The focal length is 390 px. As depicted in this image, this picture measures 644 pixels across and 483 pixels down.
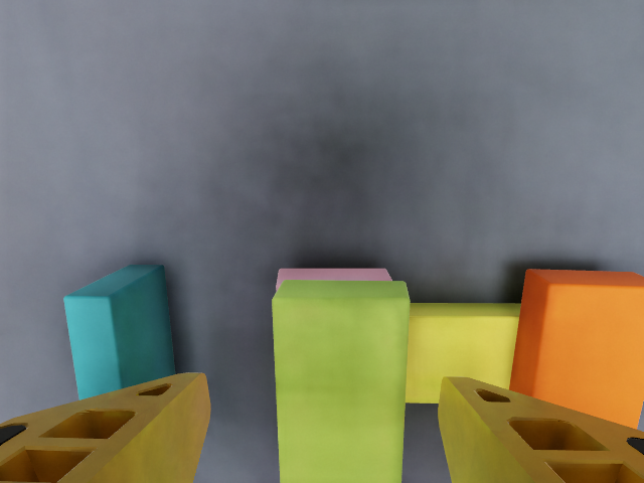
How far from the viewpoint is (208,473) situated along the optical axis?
14.6 centimetres

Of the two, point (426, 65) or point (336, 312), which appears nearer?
point (336, 312)

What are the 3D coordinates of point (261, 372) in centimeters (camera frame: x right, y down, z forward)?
(-2.1, 4.5, 13.5)

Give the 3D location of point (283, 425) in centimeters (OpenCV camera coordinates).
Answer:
(-0.9, 4.4, 9.5)

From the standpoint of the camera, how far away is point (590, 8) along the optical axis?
0.106 meters

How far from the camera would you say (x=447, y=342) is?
116 millimetres

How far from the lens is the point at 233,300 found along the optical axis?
5.09 inches

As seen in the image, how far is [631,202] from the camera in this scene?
117mm

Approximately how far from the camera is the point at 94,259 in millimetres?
128

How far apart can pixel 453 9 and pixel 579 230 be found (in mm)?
74

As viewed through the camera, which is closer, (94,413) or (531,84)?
(94,413)

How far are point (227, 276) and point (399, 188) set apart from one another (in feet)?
0.200

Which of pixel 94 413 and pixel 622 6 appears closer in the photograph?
pixel 94 413

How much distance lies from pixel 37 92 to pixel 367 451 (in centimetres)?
13.6

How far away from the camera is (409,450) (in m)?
0.140

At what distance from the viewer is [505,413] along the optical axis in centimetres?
7.1

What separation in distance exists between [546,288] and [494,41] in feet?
0.223
